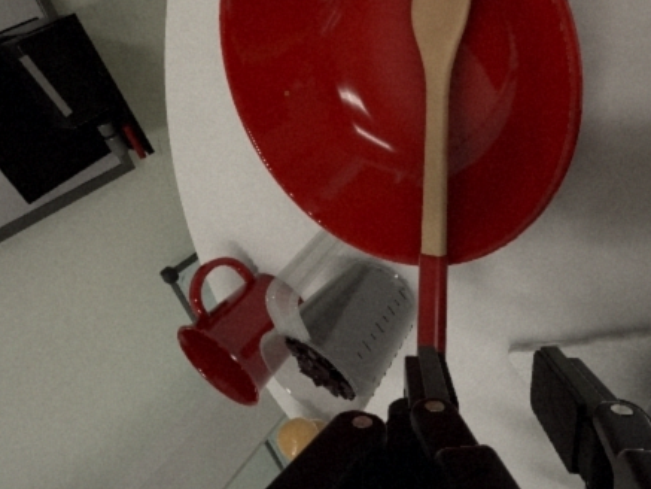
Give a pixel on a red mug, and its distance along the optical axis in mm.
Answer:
(213,337), 368 mm

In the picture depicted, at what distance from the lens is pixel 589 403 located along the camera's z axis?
0.119 m

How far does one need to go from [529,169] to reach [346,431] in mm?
134

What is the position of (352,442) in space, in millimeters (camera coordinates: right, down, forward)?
(6, 45, 105)

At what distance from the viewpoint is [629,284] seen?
226 mm

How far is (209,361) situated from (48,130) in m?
0.513

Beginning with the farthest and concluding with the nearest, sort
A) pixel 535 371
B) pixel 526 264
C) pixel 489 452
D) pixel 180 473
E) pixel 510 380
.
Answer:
pixel 180 473 → pixel 510 380 → pixel 526 264 → pixel 535 371 → pixel 489 452

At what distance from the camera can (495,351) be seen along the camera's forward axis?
0.311 metres

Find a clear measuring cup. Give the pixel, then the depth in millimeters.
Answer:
[356, 295], 301 millimeters

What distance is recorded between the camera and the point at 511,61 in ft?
0.646

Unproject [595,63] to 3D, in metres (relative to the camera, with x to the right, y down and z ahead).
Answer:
(0.108, -0.072, 0.185)

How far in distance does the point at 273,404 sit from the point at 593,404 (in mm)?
906

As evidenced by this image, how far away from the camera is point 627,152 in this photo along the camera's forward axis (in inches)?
7.67

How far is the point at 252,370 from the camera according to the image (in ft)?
1.223

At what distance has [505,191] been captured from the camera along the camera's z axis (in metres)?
0.202

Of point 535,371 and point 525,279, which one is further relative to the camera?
point 525,279

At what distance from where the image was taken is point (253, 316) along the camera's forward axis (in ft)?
1.286

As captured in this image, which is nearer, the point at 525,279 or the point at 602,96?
the point at 602,96

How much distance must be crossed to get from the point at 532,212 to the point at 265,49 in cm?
14.6
